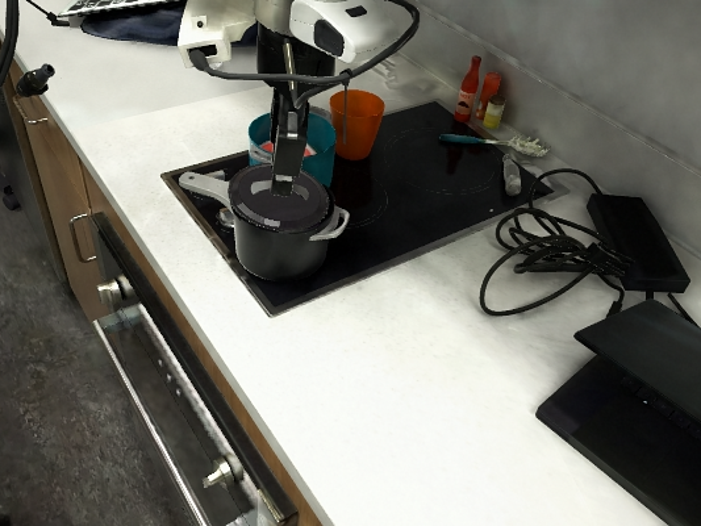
Input: Order the black pot at (288, 254) and the oven door at (187, 460) by distance to the camera: which is closest?
Output: the black pot
Input: How far away does the black power adapter at (633, 225) sit from the point where this was shot (centimeters)?
Output: 85.7 cm
Input: Quick sanity check: the spot at pixel (199, 112) more than 210 cm out from the camera?
Output: no
Input: How far off is the spot at pixel (268, 426) from whoever took this picture (centimeters)?
Output: 61.5 cm
Input: From the camera, how far is the spot at pixel (69, 258) (centimeters)?
Output: 159.3 cm
Input: Is it the spot at pixel (80, 467) or the spot at pixel (271, 272) that's closer to the camera?
Output: the spot at pixel (271, 272)
